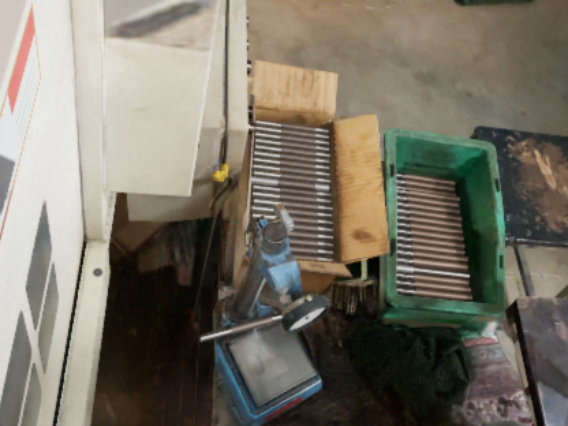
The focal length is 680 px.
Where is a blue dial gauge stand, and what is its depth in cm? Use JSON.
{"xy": [249, 369], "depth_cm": 95.5}
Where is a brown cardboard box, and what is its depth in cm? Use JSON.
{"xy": [358, 206], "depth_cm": 107.3}
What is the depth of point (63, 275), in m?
0.73
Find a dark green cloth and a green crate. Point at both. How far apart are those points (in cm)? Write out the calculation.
Dark green cloth: at (429, 400), depth ≈ 102.0 cm
Green crate: at (490, 280), depth ≈ 108.8 cm
Offset across the image ≈ 19.5 cm
Depth offset = 108.8 - 102.0 = 6.8 cm
Distance = √(offset across the image² + depth offset²) = √(19.5² + 6.8²) = 20.7 cm
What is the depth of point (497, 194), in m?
1.14
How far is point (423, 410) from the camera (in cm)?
101.7
